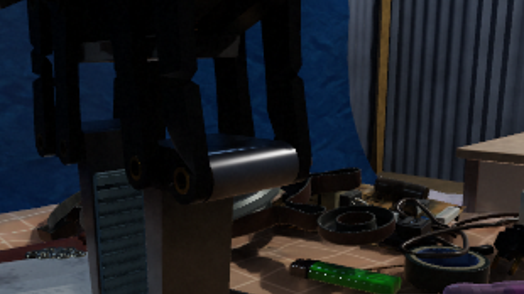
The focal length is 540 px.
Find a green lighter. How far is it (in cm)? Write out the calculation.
Pixel: (359, 276)
Endpoints: (289, 265), (400, 287)
Span in pixels = sqrt((400 - 289)**2 + (287 - 265)**2) = 113 px
True span ~ 8.2 cm
Depth = focal length * true span / span in pixels = 540 * 8.2 / 113 = 39.2 cm
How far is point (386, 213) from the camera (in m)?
0.42
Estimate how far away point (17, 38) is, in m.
1.75
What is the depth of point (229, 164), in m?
0.12
